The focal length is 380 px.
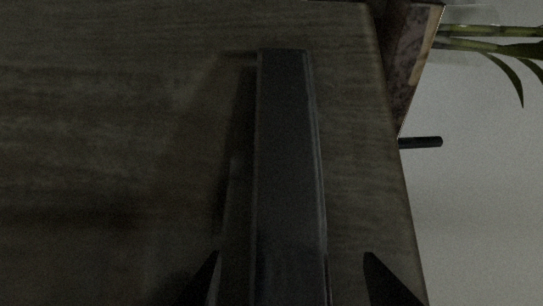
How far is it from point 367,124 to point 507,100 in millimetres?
675

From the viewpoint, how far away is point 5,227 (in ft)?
0.43

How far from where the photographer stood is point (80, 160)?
0.14 metres

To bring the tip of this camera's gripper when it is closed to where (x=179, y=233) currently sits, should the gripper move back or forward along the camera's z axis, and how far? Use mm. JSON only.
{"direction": "forward", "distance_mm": 21}

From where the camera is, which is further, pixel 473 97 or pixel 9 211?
pixel 473 97

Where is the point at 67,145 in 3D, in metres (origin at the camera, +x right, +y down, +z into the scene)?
(-0.078, -0.003, 0.147)

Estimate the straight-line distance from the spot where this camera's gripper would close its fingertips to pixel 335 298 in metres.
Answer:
0.03

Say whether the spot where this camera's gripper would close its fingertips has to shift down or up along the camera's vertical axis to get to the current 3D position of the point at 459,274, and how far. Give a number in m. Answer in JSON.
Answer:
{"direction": "down", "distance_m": 0.289}

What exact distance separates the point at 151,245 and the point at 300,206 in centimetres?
5.4

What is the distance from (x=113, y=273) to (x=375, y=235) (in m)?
0.09

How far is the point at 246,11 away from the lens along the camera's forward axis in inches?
7.42

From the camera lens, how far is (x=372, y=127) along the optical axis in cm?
15.8

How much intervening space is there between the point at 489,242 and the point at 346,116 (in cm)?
95.7

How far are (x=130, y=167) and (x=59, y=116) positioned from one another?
3.9 centimetres

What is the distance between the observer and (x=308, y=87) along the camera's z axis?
0.473ft

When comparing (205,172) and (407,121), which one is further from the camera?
(407,121)

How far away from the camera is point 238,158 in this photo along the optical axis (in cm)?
14.8

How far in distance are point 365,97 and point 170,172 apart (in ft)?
0.28

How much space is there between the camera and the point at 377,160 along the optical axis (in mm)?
151

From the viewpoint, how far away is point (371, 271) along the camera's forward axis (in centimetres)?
10.2

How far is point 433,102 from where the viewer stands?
2.303 ft

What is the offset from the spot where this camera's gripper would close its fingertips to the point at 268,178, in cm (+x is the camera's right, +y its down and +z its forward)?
(-0.7, -2.2, 0.7)

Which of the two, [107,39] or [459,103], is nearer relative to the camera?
[107,39]

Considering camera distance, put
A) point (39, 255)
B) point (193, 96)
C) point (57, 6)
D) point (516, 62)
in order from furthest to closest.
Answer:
point (516, 62)
point (57, 6)
point (193, 96)
point (39, 255)

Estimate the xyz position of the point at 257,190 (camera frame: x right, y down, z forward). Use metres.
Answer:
(-0.004, 0.011, 0.117)

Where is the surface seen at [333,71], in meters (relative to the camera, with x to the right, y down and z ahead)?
(0.028, -0.036, 0.172)

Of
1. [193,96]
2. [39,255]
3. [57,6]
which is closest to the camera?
[39,255]
